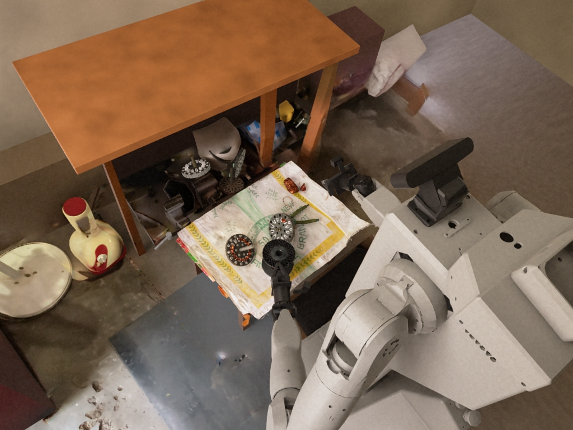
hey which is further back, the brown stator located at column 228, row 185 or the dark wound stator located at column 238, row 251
The brown stator.
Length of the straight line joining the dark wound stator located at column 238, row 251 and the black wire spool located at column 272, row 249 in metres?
~0.14 m.
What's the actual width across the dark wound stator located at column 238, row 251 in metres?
~0.11 m.
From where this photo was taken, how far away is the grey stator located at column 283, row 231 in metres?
~1.72 m.
